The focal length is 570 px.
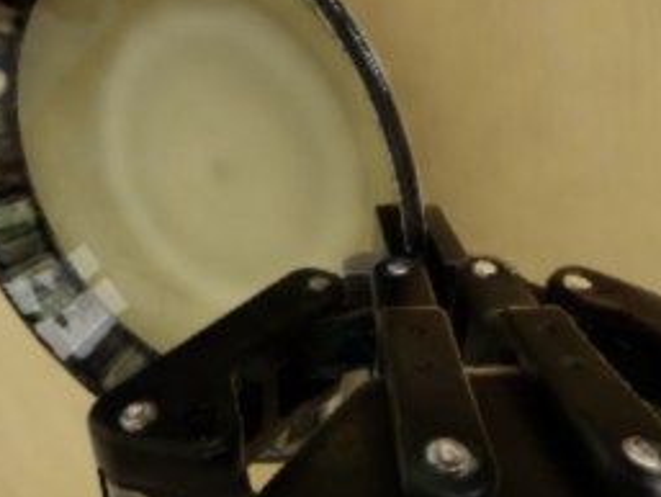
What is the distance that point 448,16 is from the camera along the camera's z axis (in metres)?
0.17

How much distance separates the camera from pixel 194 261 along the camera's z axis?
0.25 metres

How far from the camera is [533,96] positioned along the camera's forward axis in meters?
0.17

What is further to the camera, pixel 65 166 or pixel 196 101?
pixel 65 166

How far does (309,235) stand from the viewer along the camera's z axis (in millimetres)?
212

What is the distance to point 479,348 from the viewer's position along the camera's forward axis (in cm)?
11.6

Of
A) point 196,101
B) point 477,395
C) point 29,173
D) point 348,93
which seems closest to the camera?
point 477,395

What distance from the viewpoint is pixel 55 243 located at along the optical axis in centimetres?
24.7

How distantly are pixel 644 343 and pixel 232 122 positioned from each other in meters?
0.15

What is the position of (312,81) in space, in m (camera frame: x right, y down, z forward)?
(-0.006, -0.055, 0.184)

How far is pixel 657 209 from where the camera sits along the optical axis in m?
0.17

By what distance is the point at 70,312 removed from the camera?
0.25 meters

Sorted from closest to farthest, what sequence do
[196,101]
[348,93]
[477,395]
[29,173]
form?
[477,395] → [348,93] → [196,101] → [29,173]

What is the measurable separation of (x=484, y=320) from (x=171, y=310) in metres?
0.17

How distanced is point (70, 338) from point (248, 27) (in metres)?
0.15

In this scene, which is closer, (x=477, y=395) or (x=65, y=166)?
(x=477, y=395)

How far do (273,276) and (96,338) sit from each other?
3.39 inches

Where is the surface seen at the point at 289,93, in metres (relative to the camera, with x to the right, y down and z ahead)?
(-0.014, -0.052, 0.191)

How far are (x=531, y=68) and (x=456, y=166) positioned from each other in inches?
1.51

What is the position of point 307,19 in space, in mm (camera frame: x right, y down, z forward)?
(-7, -66, 163)

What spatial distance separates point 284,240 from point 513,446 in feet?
0.48

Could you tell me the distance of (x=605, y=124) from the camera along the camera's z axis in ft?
0.55

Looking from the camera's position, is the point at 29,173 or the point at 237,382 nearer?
the point at 237,382
